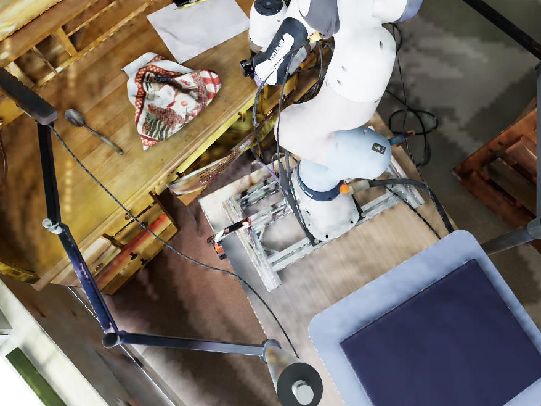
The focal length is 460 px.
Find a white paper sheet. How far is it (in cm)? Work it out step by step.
Position in the image: (200, 33)
Edges: (162, 40), (236, 2)
Apparent size = √((236 - 162)² + (40 - 2)²) = 83 px
Real size ≈ 27.8 cm
Distance = focal length · real size / apparent size = 460 · 27.8 / 83 = 154.1 cm
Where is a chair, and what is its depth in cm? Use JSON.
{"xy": [201, 179], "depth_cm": 141.0}
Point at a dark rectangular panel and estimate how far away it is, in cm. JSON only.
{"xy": [463, 369], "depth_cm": 94.7}
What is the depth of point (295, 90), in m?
1.85
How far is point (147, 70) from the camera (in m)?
1.39
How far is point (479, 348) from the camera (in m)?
0.96
